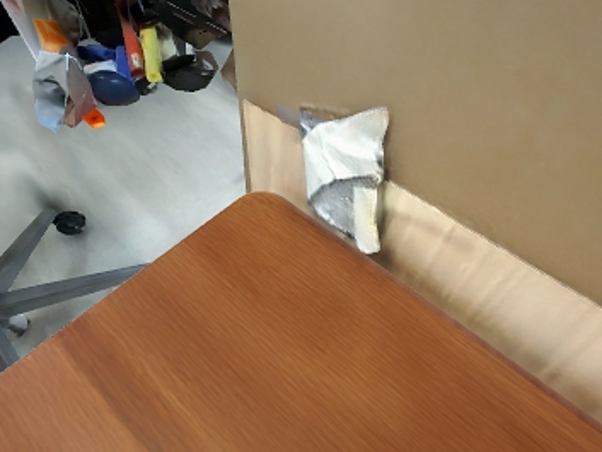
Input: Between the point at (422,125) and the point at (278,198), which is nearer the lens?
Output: The point at (422,125) is closer.
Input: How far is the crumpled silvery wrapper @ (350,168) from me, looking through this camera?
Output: 5.6 inches from the camera.
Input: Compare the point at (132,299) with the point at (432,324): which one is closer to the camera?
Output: the point at (432,324)
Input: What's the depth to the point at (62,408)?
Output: Maybe 5.1 inches.
